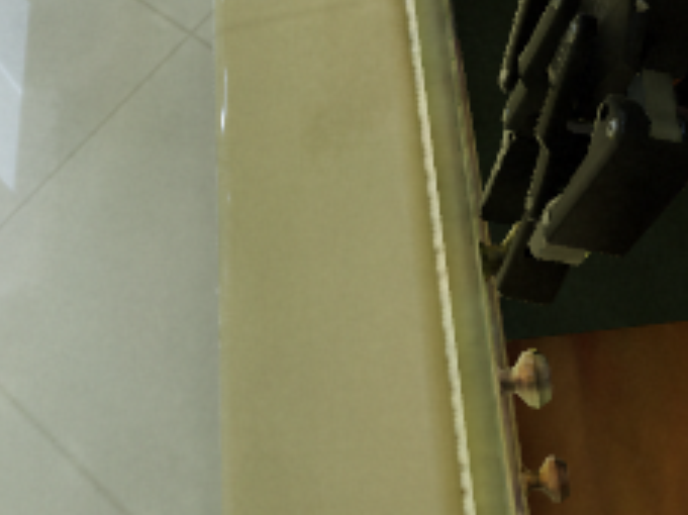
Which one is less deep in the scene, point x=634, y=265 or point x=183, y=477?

point x=183, y=477

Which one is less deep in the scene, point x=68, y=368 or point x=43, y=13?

point x=68, y=368

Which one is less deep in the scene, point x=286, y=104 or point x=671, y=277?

point x=286, y=104

